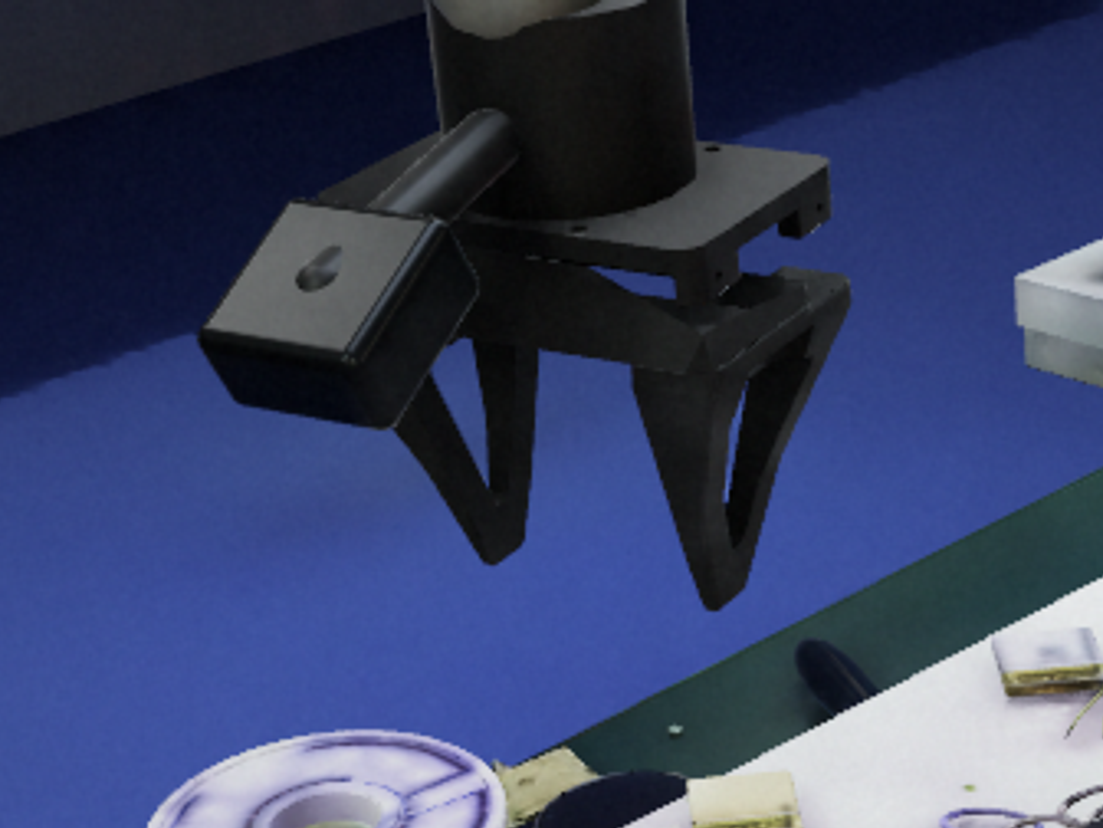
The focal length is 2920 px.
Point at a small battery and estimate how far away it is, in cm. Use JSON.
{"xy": [746, 803], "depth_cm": 61.6}
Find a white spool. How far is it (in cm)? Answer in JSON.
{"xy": [290, 826], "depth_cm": 51.8}
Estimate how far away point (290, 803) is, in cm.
51.7
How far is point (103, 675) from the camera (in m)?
2.47
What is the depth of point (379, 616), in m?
2.54
